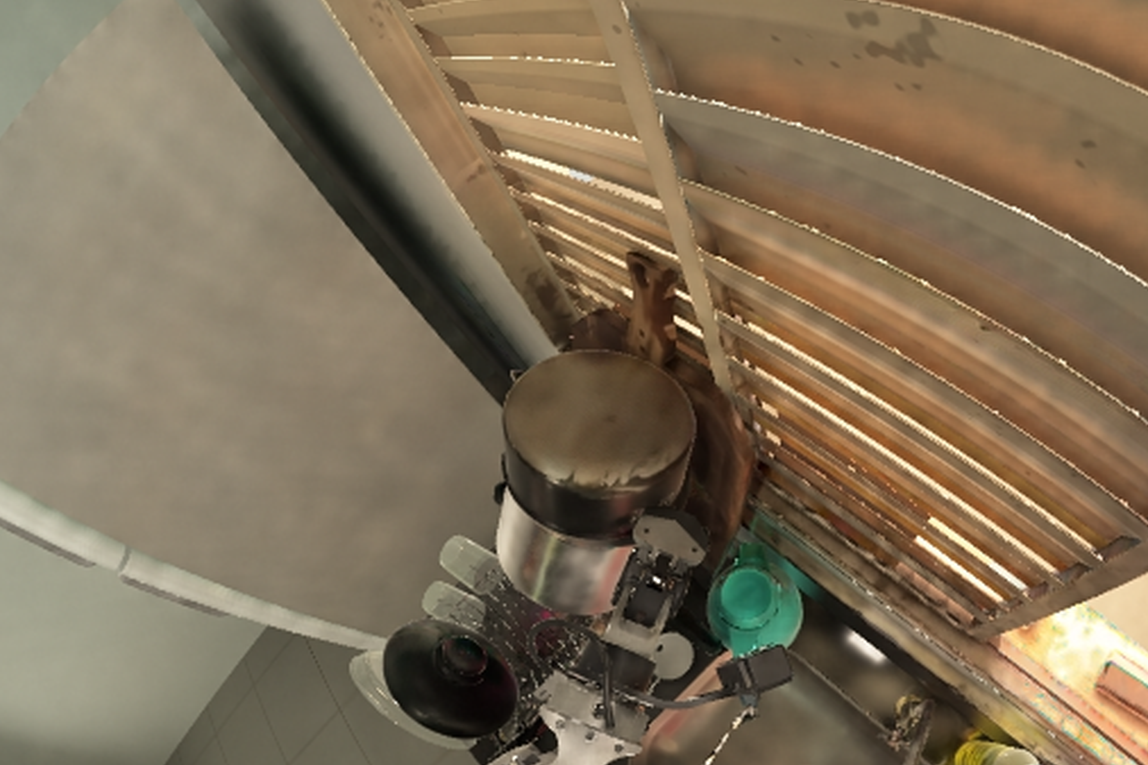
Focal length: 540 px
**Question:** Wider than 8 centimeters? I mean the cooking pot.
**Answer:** yes

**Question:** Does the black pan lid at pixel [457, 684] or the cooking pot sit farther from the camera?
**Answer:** the black pan lid

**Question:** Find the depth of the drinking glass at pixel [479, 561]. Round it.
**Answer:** 74 centimeters

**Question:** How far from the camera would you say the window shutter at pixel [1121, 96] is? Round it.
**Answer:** 8 centimeters

